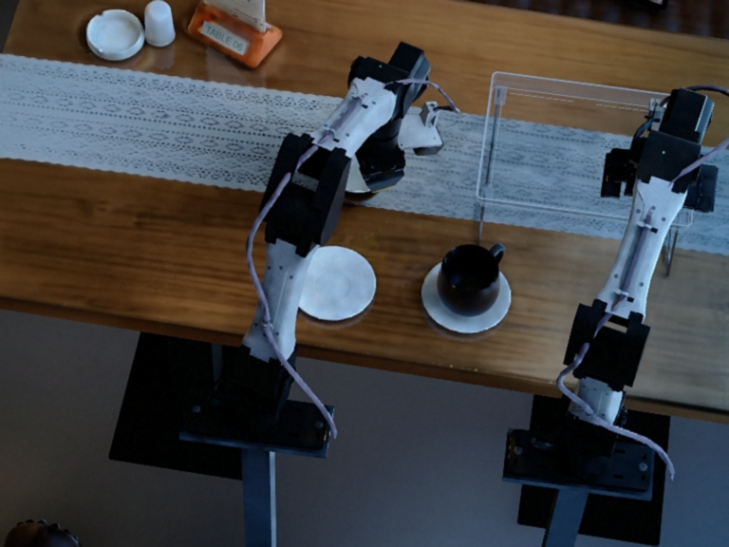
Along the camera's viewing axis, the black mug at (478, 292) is 2.9 metres out.
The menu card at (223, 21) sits 3.2 metres from the camera.
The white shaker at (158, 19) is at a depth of 3.2 metres.
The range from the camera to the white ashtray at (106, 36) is 3.2 metres.
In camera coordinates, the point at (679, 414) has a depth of 2.9 metres.
